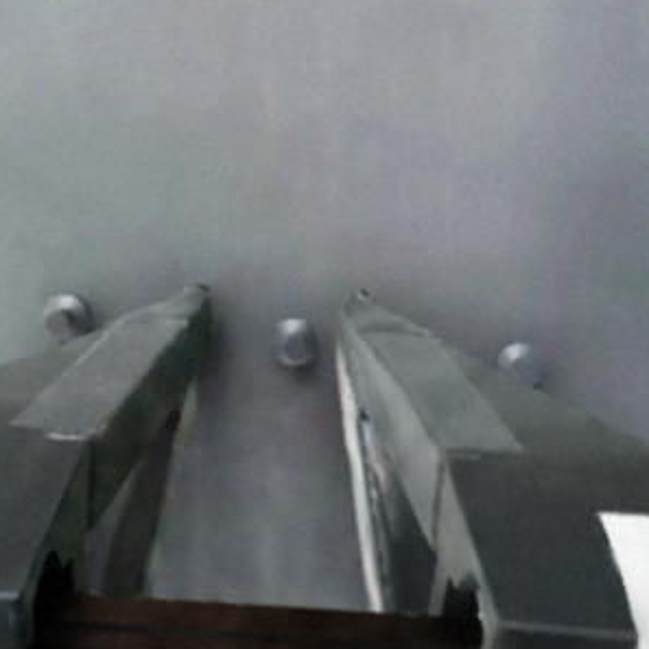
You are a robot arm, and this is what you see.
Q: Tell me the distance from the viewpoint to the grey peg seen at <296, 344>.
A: 15.9 cm
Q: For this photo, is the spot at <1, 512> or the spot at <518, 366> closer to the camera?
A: the spot at <1, 512>
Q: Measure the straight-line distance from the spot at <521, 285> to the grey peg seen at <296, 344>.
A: 4.1 cm
